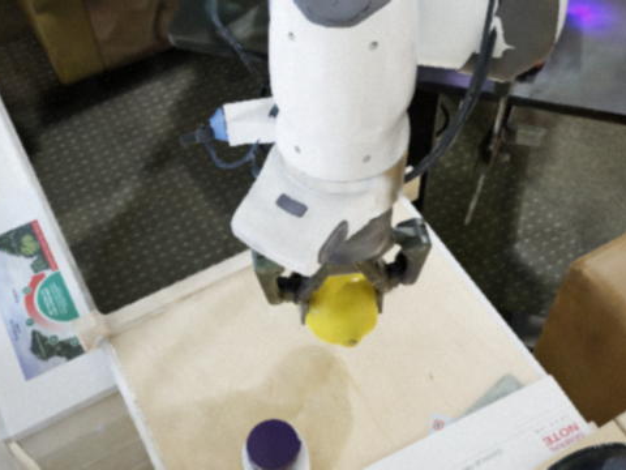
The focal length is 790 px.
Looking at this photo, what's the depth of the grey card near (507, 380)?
The estimated depth of the grey card near (507, 380) from the camera is 71.8cm.
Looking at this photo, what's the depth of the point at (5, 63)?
The estimated depth of the point at (5, 63) from the camera is 200.9cm.
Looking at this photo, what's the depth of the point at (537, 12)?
The estimated depth of the point at (537, 12) from the camera is 47.1cm.
